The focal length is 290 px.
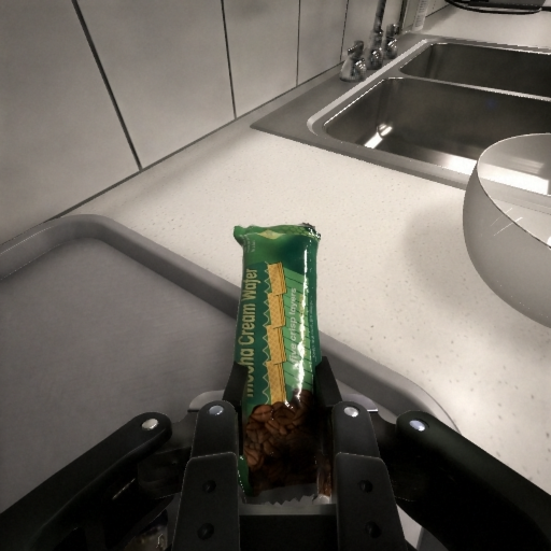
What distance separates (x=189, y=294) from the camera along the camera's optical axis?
256mm

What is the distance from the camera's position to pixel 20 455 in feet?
0.581

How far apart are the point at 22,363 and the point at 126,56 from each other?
12.86 inches

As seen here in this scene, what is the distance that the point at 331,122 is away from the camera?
1.708ft

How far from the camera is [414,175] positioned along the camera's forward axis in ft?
1.254

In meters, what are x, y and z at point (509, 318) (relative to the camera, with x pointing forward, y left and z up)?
(0.239, -0.193, -0.035)

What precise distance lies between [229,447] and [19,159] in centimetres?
35.1

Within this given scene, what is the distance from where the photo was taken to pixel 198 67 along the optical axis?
0.401m

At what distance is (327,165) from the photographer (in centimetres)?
40.4

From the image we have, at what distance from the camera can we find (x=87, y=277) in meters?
0.271

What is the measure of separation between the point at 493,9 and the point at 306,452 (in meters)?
1.856

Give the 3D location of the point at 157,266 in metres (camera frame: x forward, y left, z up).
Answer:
(0.269, 0.109, 0.008)

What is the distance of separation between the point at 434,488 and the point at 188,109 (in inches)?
18.86

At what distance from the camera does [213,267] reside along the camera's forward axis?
0.281m

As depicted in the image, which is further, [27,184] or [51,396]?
[27,184]

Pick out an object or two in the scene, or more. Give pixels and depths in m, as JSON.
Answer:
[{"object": "green wrapped snack bar", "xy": [295, 467], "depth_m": 0.114}]

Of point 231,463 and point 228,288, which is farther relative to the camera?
point 228,288

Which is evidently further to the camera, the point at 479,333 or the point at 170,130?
the point at 170,130
